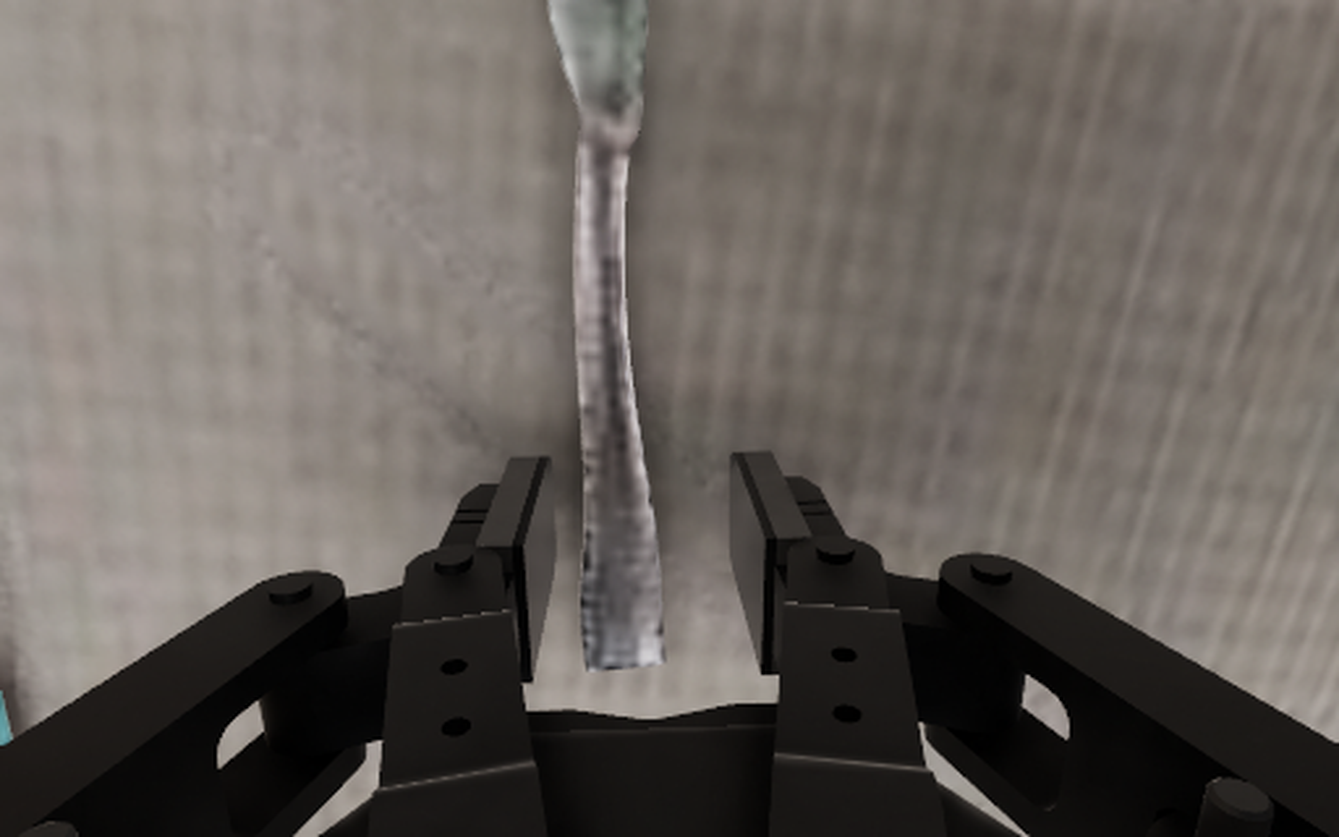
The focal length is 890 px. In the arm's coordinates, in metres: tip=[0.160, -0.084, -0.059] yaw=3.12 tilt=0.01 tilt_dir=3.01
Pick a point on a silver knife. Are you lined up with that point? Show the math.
Silver knife: pixel (615, 85)
Where the gripper would land: (639, 463)
Error right in the image: about -0.003 m
Error up in the image: about 0.072 m
Image right, in the arm's axes = (cos(yaw), sin(yaw)) = (cos(3.12), sin(3.12)) = (-1.000, 0.022)
Image up, in the arm's axes = (-sin(yaw), cos(yaw)) = (-0.022, -1.000)
Move = error right * image right + error up * image up = -0.003 * (-1.000, 0.022) + 0.072 * (-0.022, -1.000) = (0.001, -0.072) m
New position = tip + move = (0.160, -0.084) + (0.001, -0.072) = (0.161, -0.156) m
Distance to move = sqrt(0.001^2 + (-0.072)^2) = 0.072 m
Lined up (within 0.02 m)? 0.072 >= 0.02, so no
